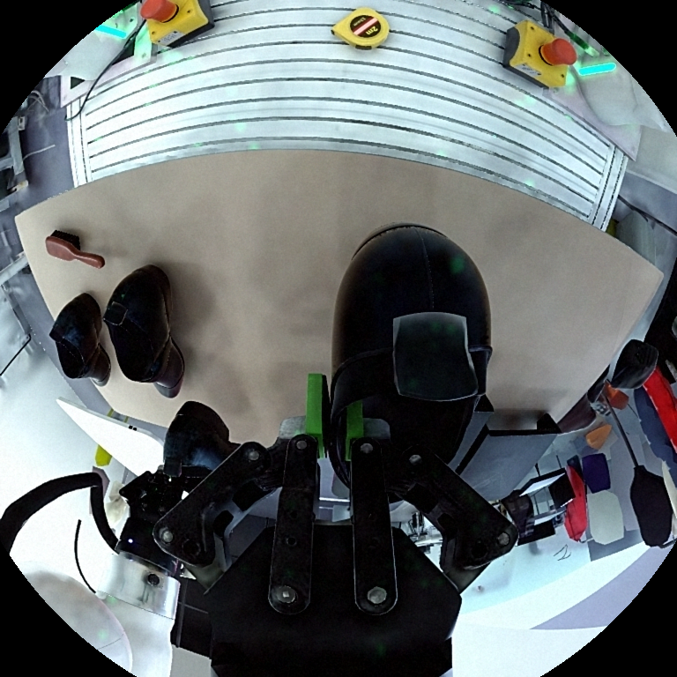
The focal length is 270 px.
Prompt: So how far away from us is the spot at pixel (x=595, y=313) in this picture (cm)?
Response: 29.5 centimetres

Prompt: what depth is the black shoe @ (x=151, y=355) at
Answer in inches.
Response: 11.2 inches

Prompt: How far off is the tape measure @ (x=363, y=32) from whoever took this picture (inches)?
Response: 6.8 inches

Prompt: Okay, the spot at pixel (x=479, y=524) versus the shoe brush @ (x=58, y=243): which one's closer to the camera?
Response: The spot at pixel (x=479, y=524)

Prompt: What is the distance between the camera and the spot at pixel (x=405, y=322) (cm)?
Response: 7.3 centimetres

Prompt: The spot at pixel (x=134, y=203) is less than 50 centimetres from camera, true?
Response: Yes

